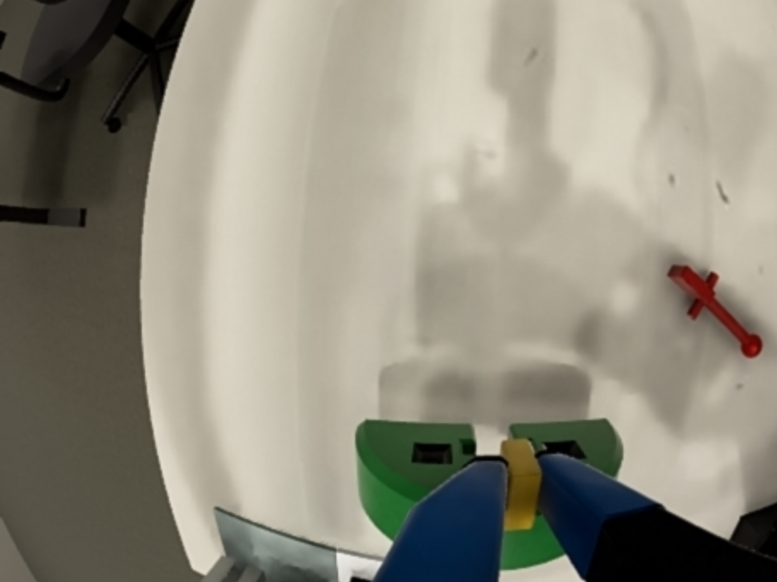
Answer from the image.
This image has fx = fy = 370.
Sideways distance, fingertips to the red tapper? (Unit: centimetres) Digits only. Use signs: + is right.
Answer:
9.8
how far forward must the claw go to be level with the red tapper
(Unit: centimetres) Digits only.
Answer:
5.1
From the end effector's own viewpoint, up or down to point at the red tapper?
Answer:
up
